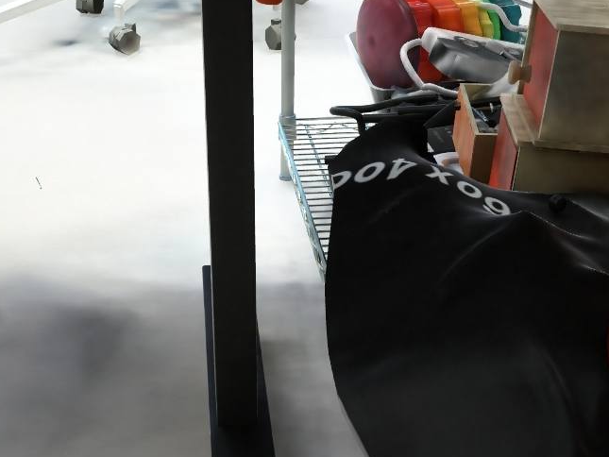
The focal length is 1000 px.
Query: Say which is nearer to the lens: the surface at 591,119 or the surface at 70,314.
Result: surface at 591,119
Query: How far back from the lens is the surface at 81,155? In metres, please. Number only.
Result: 1.85
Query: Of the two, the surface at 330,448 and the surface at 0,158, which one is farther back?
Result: surface at 0,158
